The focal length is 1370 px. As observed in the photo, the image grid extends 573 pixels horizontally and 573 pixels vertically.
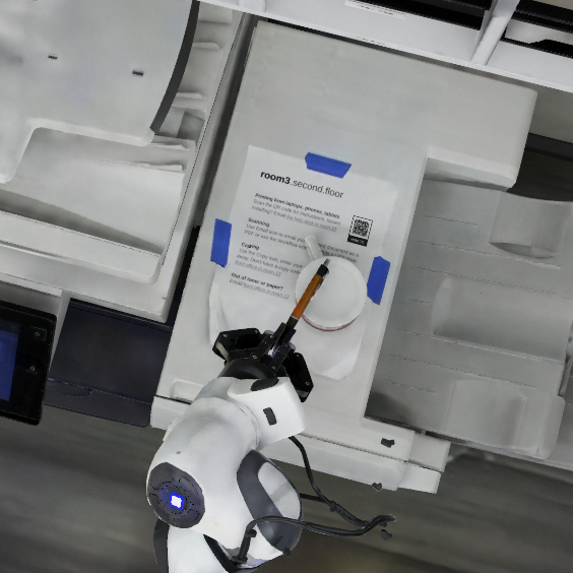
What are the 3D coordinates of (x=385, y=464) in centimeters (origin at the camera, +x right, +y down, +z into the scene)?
(13.1, 23.6, 182.6)

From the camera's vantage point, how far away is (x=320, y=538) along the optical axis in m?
2.792

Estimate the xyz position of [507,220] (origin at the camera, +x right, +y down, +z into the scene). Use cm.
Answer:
(30.8, -9.1, 191.7)

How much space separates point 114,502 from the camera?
2.800 meters

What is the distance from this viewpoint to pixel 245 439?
148.5 cm

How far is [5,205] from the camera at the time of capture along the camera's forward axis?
171.5 cm

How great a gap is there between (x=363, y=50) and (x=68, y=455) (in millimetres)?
1267

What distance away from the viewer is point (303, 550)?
2.789 meters

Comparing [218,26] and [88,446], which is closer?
[218,26]

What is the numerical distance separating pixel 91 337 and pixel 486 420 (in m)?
0.579

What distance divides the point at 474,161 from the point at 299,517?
0.630 metres

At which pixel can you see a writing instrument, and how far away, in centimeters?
(324, 270), 171.7 centimeters

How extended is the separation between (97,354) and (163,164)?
403 millimetres

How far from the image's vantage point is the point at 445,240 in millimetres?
1936

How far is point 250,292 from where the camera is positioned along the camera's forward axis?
6.072 ft

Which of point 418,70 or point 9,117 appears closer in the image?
point 9,117

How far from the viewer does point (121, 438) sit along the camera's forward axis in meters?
2.818

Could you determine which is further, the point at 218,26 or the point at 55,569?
the point at 55,569
